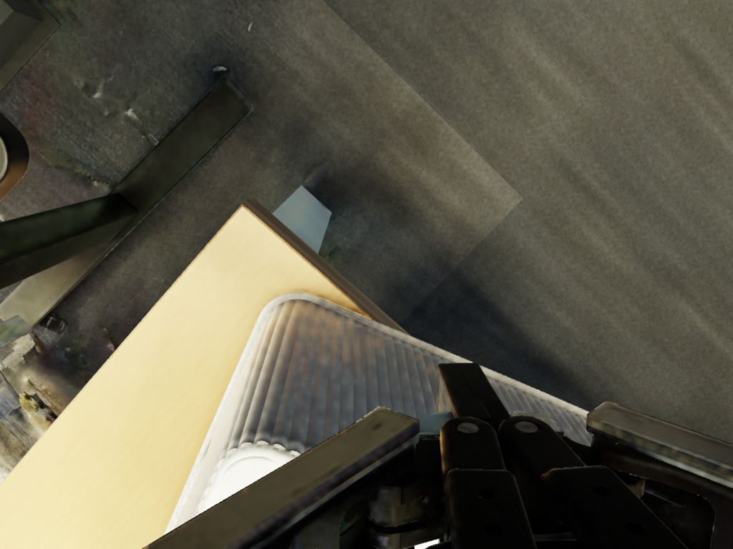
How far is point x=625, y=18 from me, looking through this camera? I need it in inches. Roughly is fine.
40 inches

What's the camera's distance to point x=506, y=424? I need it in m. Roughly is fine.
0.12 meters

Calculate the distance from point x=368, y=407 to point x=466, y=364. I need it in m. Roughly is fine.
0.10 meters

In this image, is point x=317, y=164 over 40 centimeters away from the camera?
yes

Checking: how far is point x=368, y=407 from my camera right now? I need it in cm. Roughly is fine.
26 centimeters

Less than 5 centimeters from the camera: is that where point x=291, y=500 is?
no

